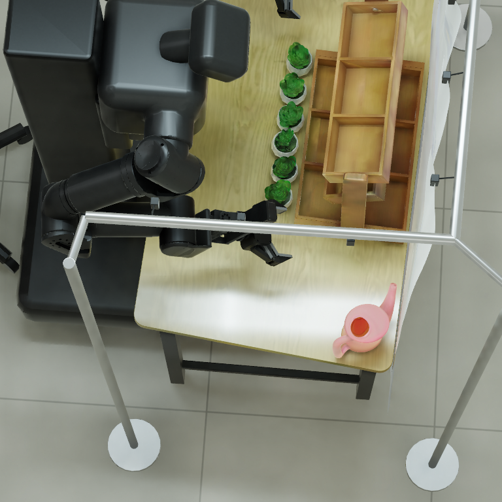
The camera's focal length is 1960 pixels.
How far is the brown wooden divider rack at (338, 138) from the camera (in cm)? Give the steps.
Actual size ≈ 25.8 cm
Edge pixels: (308, 108), (418, 120)
Apparent size = √((418 − 308)² + (120 − 108)²) = 111 px
Depth = focal length × actual size ÷ apparent size = 1960 × 25.8 ÷ 111 = 455.6 cm
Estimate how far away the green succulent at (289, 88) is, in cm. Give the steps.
Actual size ≈ 6.1 cm
Edge pixels: (280, 88), (306, 88)
Apparent size = 306 − 280 = 26 px
Depth = focal length × actual size ÷ apparent size = 1960 × 6.1 ÷ 26 = 459.8 cm
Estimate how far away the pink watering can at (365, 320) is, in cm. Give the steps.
Actual size ≈ 9.5 cm
Edge pixels: (349, 312), (387, 331)
Apparent size = √((387 − 349)² + (331 − 312)²) = 42 px
Depth = focal length × actual size ÷ apparent size = 1960 × 9.5 ÷ 42 = 443.3 cm
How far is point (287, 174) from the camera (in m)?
4.494
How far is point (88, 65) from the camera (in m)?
3.879
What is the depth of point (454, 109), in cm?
538.0
